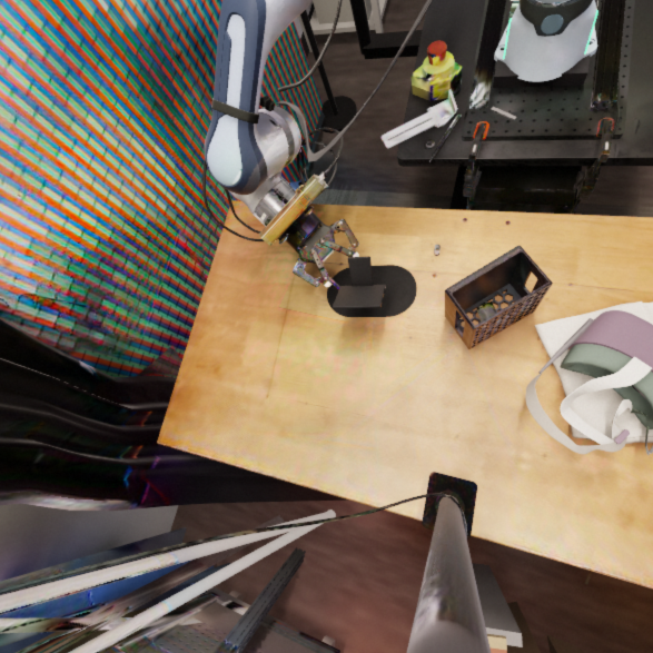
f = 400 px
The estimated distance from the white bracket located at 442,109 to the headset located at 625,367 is sixty-eight centimetres.
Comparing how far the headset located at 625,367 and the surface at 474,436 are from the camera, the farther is the surface at 474,436.
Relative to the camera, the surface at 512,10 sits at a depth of eighty-one centimetres.
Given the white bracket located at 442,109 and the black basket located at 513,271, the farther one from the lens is the white bracket.
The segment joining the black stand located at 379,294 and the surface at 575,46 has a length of sixty-one centimetres.
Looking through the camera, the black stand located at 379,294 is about sixty-nine centimetres away.
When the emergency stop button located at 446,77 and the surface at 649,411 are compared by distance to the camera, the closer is the surface at 649,411.
